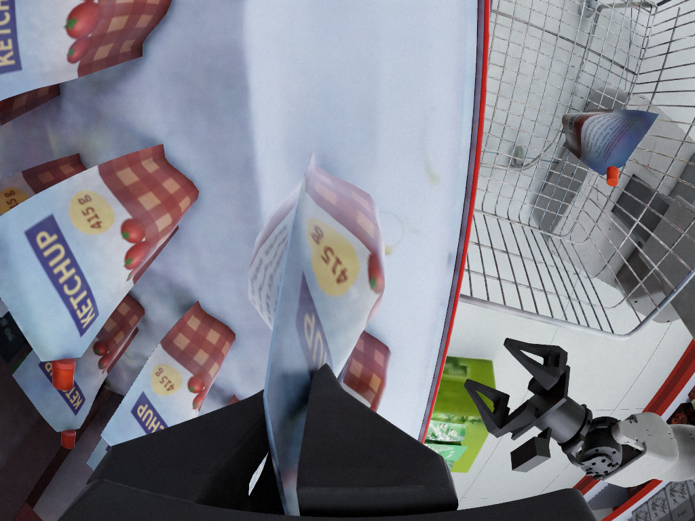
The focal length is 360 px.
Looking at this photo, is the wire shopping cart at column 514, row 163 farther from the camera than the green packets at column 451, row 433? Write 1 for yes and 0 for no. 0
Is the point at column 405, row 8 further away from the camera than the point at column 519, row 399? Write 1 for yes and 0 for no. 0
What depth would a depth sensor at the camera report for the point at column 687, row 173? 632 millimetres
